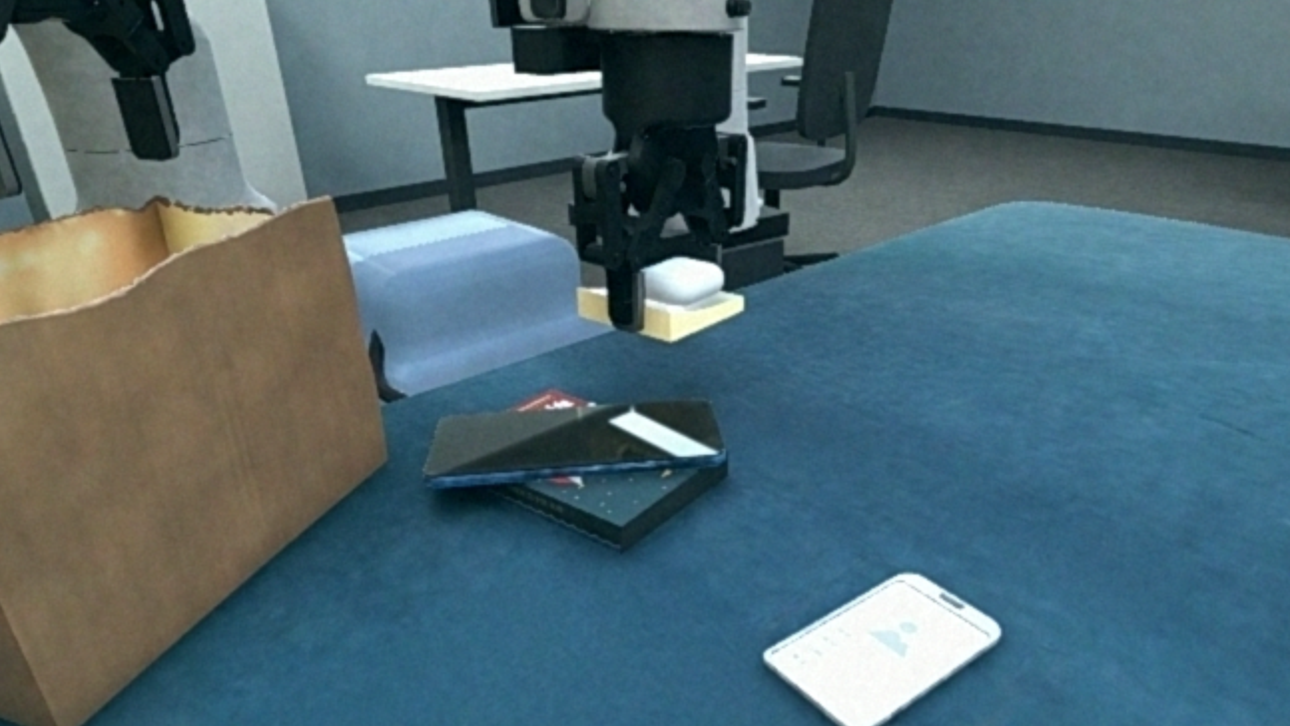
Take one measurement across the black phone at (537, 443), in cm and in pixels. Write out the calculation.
Actual span ≈ 16.3 cm
Endpoints: (429, 452), (719, 430)
Span in the image = √((719 − 429)² + (452 − 430)²) = 291 px
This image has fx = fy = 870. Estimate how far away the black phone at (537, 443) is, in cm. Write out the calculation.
Depth = focal length × actual span ÷ span in the image = 870 × 16.3 ÷ 291 = 48.7 cm
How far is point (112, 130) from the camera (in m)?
0.594
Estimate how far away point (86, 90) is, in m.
0.581
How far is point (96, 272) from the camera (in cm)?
46.6
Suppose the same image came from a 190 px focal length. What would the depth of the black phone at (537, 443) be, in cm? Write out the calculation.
Depth = focal length × actual span ÷ span in the image = 190 × 16.3 ÷ 291 = 10.6 cm
